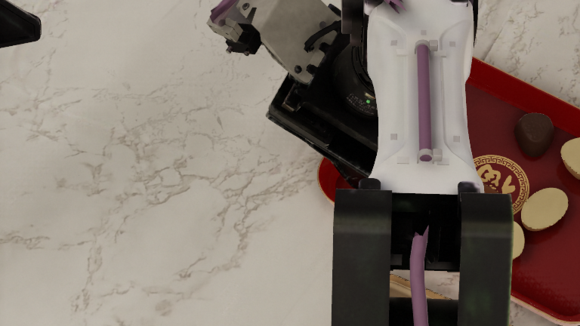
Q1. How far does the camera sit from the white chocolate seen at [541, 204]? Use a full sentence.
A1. In camera coordinates, the white chocolate seen at [541, 204] has a depth of 1.28 m.

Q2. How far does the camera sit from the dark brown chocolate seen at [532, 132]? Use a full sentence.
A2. In camera coordinates, the dark brown chocolate seen at [532, 132] has a depth of 1.31 m.

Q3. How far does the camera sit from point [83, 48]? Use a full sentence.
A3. In camera coordinates, point [83, 48] has a depth of 1.38 m.

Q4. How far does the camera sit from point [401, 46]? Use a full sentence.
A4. In camera coordinates, point [401, 46] has a depth of 0.98 m.

